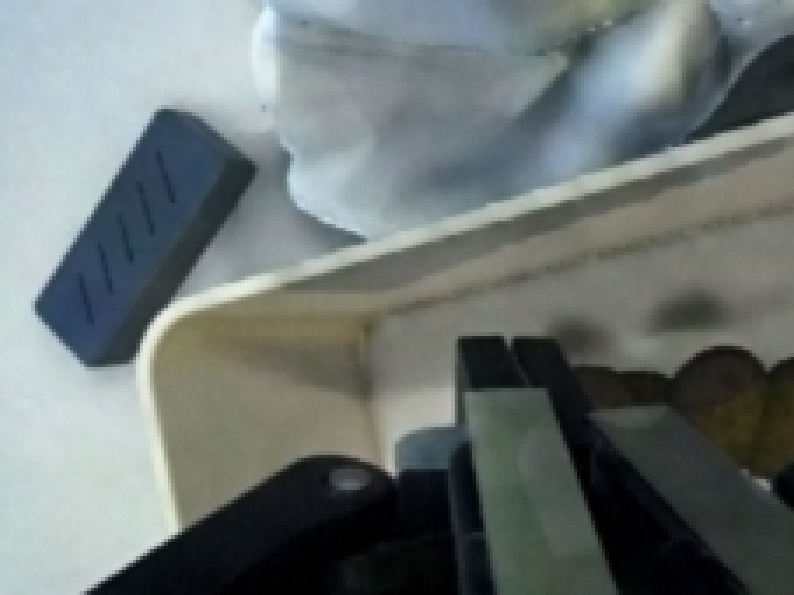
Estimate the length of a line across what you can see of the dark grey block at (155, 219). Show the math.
Actual span ≈ 12.8 cm
Opposite edges: (69, 349), (215, 129)
Span in the image = sqrt((215 - 69)^2 + (349 - 129)^2) = 264 px
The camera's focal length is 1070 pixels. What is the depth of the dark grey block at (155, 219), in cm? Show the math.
Depth = focal length * actual span / span in the image = 1070 * 12.8 / 264 = 51.9 cm
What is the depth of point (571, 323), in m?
0.444
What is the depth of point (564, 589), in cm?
8.6
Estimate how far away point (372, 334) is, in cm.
48.0
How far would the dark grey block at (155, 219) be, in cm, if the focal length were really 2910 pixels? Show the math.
Depth = focal length * actual span / span in the image = 2910 * 12.8 / 264 = 141.1 cm
